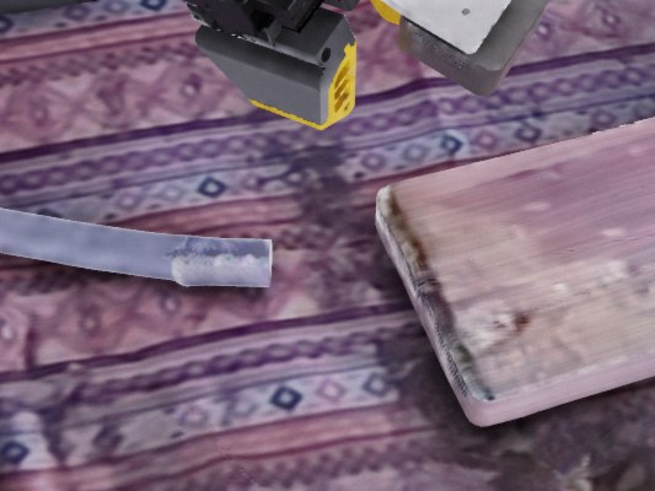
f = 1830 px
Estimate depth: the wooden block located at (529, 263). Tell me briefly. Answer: Roughly 79.3 cm.
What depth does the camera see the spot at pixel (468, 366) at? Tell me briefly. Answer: 75.8 cm, roughly.
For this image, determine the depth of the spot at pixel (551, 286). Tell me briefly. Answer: I'd say 78.5 cm.
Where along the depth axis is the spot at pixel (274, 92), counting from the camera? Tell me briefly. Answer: The depth is 69.6 cm.
